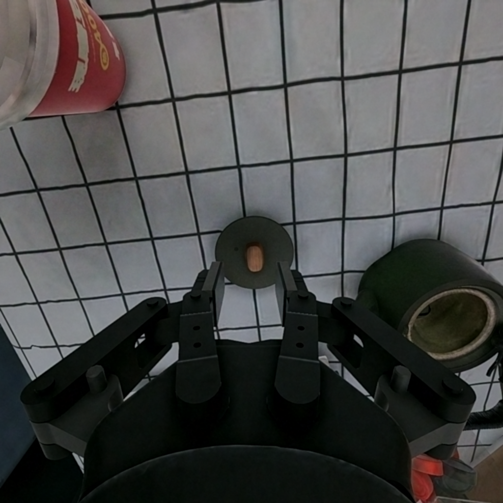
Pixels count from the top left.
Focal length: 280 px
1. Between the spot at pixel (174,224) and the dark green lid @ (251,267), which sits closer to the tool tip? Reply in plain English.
Out of the spot at pixel (174,224) and the dark green lid @ (251,267), the TCP is closer to the dark green lid @ (251,267).
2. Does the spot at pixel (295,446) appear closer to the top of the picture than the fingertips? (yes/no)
No.
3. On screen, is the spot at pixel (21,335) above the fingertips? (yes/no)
No.
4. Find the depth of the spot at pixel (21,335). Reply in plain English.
The spot at pixel (21,335) lies at roughly 25.8 cm from the camera.
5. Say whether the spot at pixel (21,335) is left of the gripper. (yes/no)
Yes.
